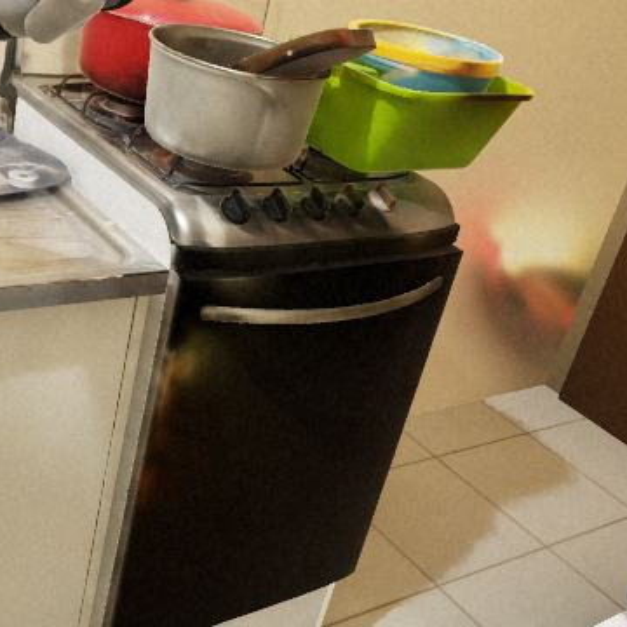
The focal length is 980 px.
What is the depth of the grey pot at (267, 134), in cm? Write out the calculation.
Real span ≈ 21.1 cm
Edges: (148, 78), (311, 119)
Span in pixels = √((311 - 148)² + (119 - 78)²) = 168 px
Distance = focal length · real span / span in pixels = 980 · 21.1 / 168 = 123.1 cm
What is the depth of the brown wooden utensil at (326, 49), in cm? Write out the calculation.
Real span ≈ 15.5 cm
Edges: (256, 73), (374, 33)
Span in pixels = √((374 - 256)² + (73 - 33)²) = 125 px
Distance = focal length · real span / span in pixels = 980 · 15.5 / 125 = 121.5 cm
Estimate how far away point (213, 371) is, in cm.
126.4
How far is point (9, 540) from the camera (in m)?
1.278
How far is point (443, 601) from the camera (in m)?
2.032
